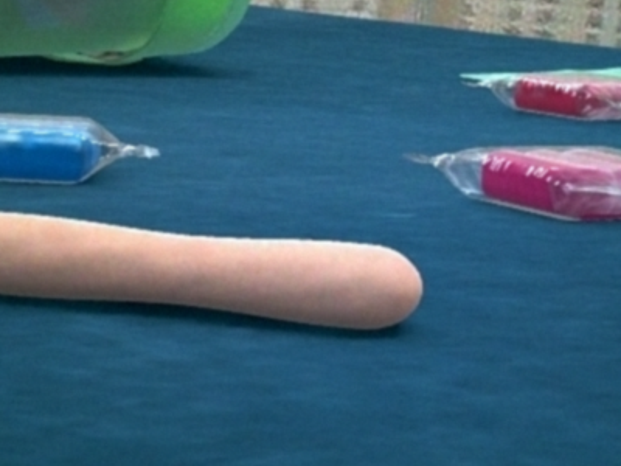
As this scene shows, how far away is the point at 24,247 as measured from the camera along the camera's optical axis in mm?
349

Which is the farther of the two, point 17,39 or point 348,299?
point 17,39

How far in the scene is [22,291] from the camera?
0.352 metres

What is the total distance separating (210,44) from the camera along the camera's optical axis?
0.820 metres

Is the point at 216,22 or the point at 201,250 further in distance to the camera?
the point at 216,22

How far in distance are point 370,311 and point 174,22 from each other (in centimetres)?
46.6

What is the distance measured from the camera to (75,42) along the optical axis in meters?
0.794

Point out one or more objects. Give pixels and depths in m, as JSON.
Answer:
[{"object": "pink wrapped block", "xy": [609, 174], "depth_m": 0.469}, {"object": "tan stick", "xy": [230, 274], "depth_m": 0.341}, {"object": "red wrapped block", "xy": [523, 87], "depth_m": 0.711}]

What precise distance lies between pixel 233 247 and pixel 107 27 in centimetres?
45.4

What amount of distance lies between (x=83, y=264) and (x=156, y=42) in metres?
0.458

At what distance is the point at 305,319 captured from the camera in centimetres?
34.1

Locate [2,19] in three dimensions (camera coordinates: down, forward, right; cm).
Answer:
(-7.0, 76.1, -10.0)

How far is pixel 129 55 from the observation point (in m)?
0.811

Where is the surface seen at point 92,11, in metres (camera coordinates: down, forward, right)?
(-0.074, 0.778, -0.073)

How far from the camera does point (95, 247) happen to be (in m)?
0.347

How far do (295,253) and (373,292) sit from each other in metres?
0.014

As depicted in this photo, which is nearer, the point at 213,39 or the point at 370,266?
the point at 370,266

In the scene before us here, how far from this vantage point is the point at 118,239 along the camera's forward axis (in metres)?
0.348
